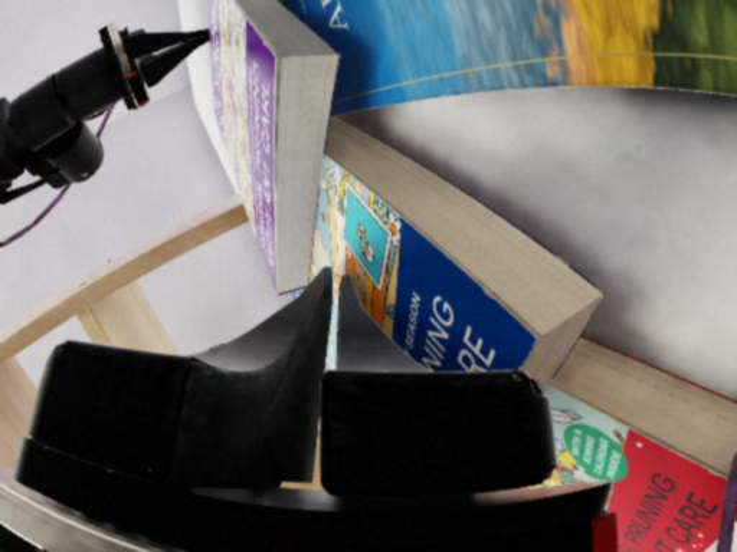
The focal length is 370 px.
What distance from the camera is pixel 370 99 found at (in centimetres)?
12.8

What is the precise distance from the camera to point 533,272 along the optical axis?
0.08m

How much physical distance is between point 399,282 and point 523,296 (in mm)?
42

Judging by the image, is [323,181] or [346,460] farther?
[323,181]

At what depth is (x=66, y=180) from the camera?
295mm

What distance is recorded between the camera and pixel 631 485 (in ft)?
0.25

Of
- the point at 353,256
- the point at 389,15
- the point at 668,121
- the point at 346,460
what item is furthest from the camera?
the point at 353,256

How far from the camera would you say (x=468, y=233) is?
0.300 feet

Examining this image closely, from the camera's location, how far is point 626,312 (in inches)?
3.43

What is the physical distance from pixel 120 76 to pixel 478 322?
30.8cm

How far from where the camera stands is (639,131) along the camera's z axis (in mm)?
62

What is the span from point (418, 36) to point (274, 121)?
5.2 cm

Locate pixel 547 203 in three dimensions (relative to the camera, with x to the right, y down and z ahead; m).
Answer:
(0.053, -0.021, 0.097)

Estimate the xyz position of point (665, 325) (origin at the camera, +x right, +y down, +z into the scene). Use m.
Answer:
(0.081, 0.014, 0.076)

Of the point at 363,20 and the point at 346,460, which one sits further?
the point at 363,20

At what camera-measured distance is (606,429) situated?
0.08m

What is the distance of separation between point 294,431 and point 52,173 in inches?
14.40
